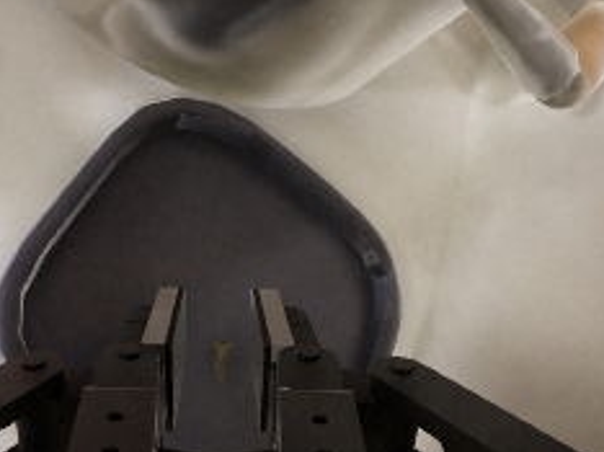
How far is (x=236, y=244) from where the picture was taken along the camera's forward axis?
0.21 m

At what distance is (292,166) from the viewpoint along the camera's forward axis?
0.732 ft

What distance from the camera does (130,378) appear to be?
10.1 centimetres

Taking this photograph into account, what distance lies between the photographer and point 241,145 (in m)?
0.22

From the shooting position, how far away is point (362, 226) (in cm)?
23.6

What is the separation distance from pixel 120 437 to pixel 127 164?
0.442 ft

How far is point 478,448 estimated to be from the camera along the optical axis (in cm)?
8.9

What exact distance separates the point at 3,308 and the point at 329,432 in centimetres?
10.9

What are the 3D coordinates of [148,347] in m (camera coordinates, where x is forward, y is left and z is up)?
(0.114, 0.031, -0.025)

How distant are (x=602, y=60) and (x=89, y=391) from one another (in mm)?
184

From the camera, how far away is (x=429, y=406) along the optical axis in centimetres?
9.9

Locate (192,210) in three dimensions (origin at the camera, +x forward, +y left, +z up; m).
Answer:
(0.202, 0.038, 0.006)

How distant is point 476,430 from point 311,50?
0.15 m

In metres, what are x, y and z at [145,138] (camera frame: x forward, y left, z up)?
(0.202, 0.055, 0.032)

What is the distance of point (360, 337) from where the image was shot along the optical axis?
0.23m

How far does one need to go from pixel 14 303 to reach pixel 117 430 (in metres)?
0.09

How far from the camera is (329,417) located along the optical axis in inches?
3.36
